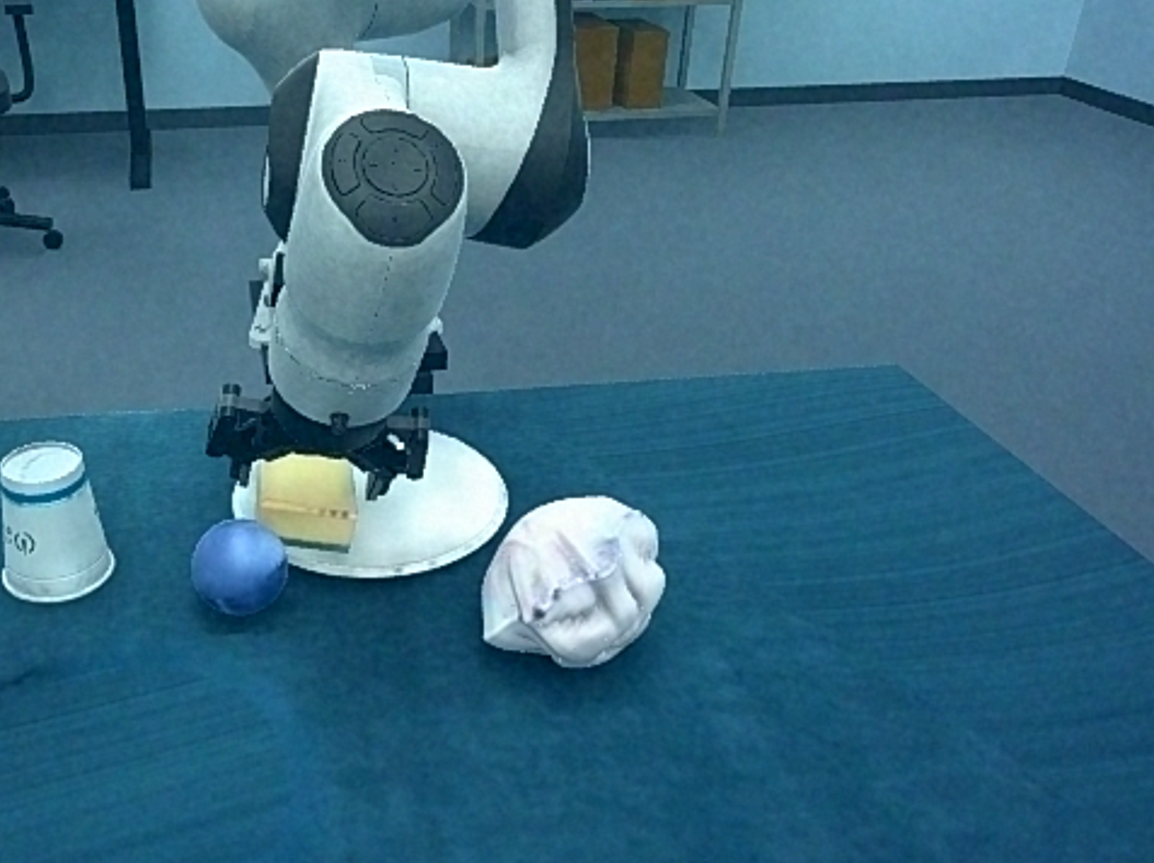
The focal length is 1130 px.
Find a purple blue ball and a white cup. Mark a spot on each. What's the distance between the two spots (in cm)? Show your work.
Purple blue ball: at (252, 576), depth ≈ 71.0 cm
White cup: at (56, 516), depth ≈ 73.2 cm
Gap in the image plane ≈ 13.5 cm
Depth gap = 73.2 − 71.0 = 2.2 cm
Total distance = √(gap in the image plane² + depth gap²) = √(13.5² + 2.2²) = 13.7 cm
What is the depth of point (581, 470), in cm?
90.8
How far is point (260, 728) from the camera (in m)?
0.65
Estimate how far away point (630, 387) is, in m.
1.03
